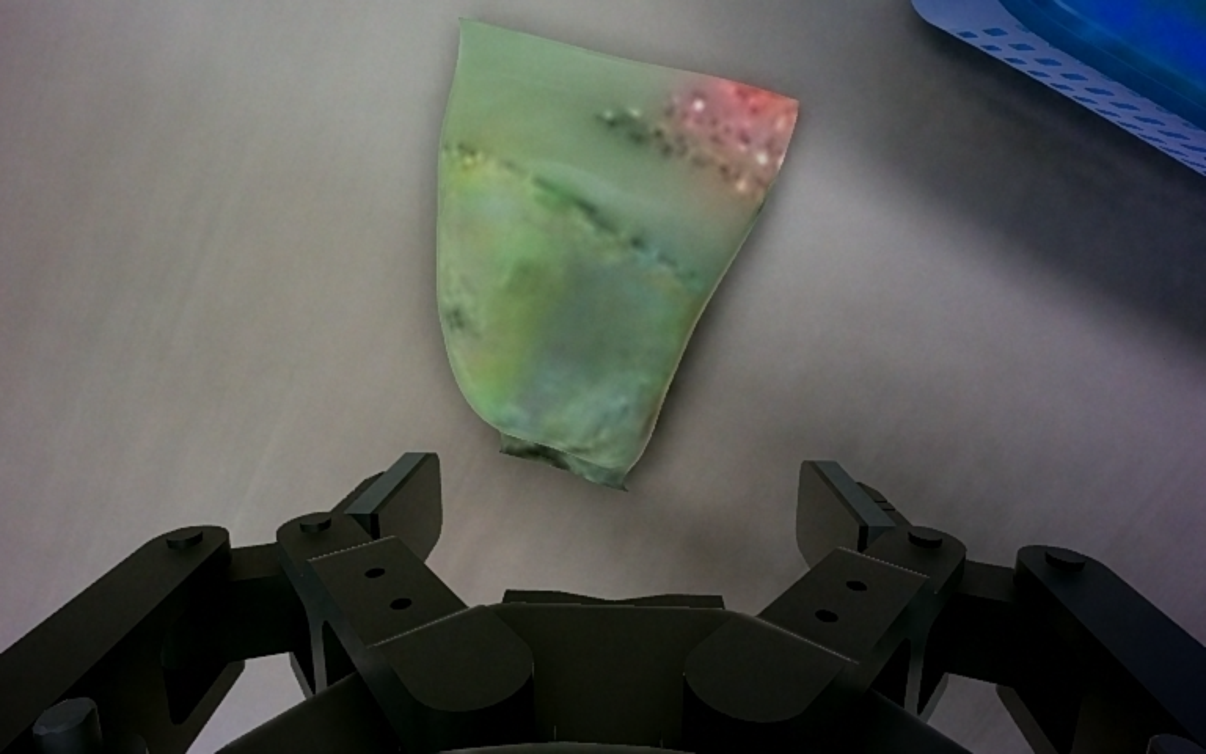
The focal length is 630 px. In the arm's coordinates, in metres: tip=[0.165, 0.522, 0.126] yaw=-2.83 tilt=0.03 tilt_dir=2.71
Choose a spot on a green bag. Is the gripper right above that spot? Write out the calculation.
Green bag: pixel (575, 292)
Going straight down, the gripper lands at: (617, 430)
Gap right in the picture ≈ -0.013 m
Gap up in the picture ≈ 0.044 m
Picture right, in the arm's axes = (cos(yaw), sin(yaw)) = (cos(-2.83), sin(-2.83)) = (-0.952, -0.307)
Picture up, in the arm's axes = (-sin(yaw), cos(yaw)) = (0.307, -0.952)
Move = gap right × picture right + gap up × picture up = -0.013 × (-0.952, -0.307) + 0.044 × (0.307, -0.952) = (0.026, -0.038) m
New position = tip + move = (0.165, 0.522) + (0.026, -0.038) = (0.191, 0.484) m
Length of the move = √(0.026² + (-0.038)²) = 0.046 m
Lined up (within 0.02 m)? 0.046 ≥ 0.02, so no
